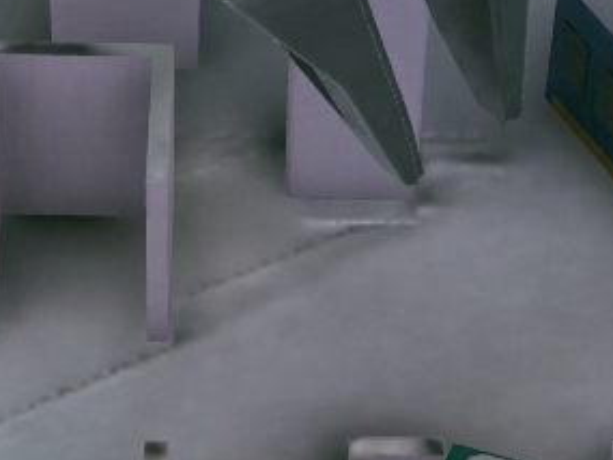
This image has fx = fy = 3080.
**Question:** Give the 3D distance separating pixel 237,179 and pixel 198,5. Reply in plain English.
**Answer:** Straight-line distance, pixel 237,179 to pixel 198,5: 1.8 in.

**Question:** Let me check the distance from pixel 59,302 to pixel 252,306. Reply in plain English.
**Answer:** A straight line from pixel 59,302 to pixel 252,306 would be 1.4 in long.

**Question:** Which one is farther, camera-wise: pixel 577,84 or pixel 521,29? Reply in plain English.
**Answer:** Of pixel 577,84 and pixel 521,29, the one with the larger depth is pixel 577,84.

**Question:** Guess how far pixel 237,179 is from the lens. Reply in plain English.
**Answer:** In camera coordinates, pixel 237,179 has a depth of 22.5 in.

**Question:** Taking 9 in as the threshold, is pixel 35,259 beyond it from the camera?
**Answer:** yes

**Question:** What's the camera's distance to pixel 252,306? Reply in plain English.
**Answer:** The distance between the lens and pixel 252,306 is 21.5 in.

